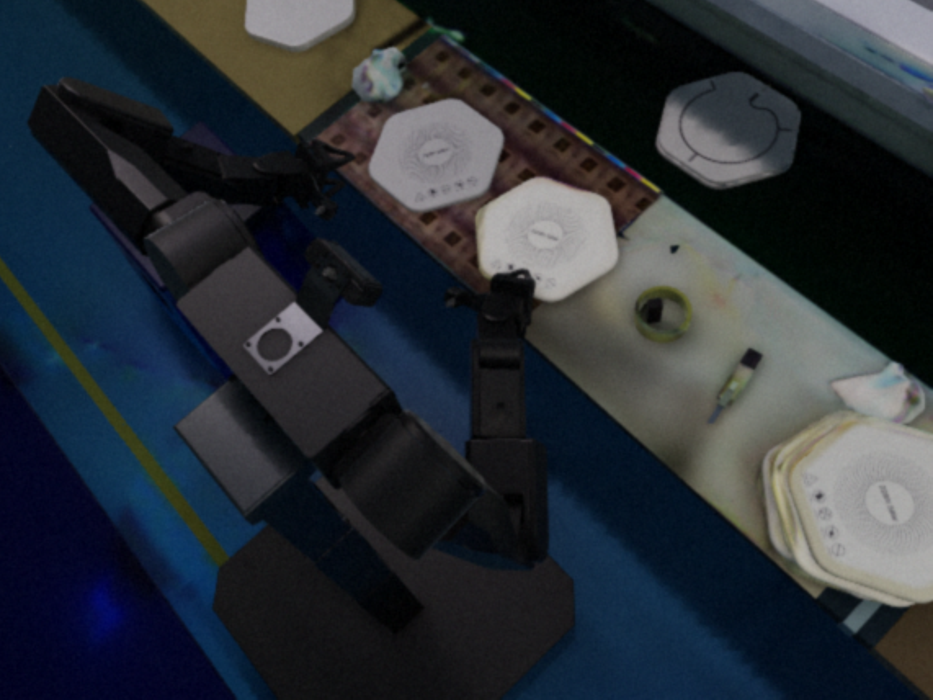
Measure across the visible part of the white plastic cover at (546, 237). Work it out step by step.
True size ≈ 26.3 cm
Edges: (483, 274), (609, 203)
Size in pixels = √((609 − 483)² + (274 − 203)²) = 145 px
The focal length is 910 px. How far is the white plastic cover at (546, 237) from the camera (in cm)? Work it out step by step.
Distance = focal length × true size ÷ size in pixels = 910 × 26.3 ÷ 145 = 165.1 cm
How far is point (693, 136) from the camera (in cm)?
166.3
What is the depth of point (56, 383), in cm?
259.2
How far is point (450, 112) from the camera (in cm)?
177.2
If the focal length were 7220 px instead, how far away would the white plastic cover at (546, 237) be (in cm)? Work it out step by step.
Distance = focal length × true size ÷ size in pixels = 7220 × 26.3 ÷ 145 = 1309.6 cm
